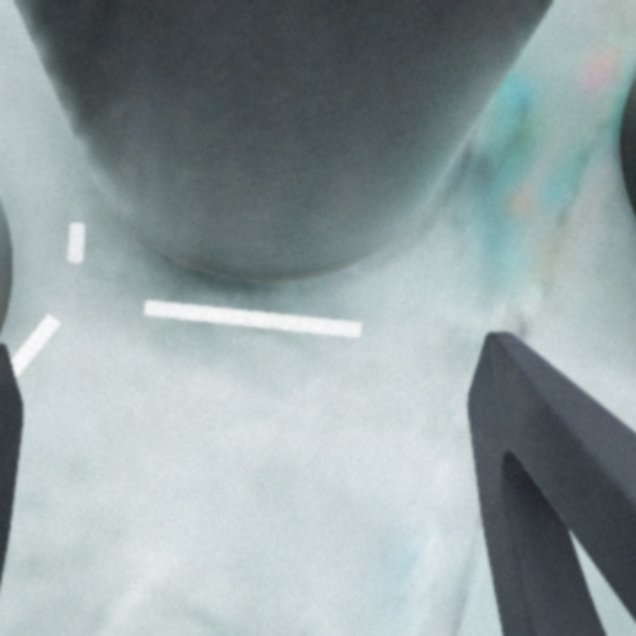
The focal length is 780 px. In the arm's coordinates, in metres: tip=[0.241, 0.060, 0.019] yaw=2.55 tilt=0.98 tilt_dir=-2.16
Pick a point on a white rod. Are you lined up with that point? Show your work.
White rod: pixel (43, 336)
Where the gripper would land if lowered straight down: (242, 422)
Gap right in the image ≈ -0.045 m
Gap up in the image ≈ 0.020 m
Image right, in the arm's axes = (cos(yaw), sin(yaw)) = (cos(2.55), sin(2.55)) = (-0.830, 0.558)
Image up, in the arm's axes = (-sin(yaw), cos(yaw)) = (-0.558, -0.830)
Move = gap right * image right + gap up * image up = -0.045 * (-0.830, 0.558) + 0.020 * (-0.558, -0.830) = (0.026, -0.042) m
Goal = tip + move = (0.241, 0.060) + (0.026, -0.042) = (0.267, 0.018) m
Length of the move = sqrt(0.026^2 + (-0.042)^2) = 0.049 m
Lined up (within 0.02 m)? 0.049 >= 0.02, so no
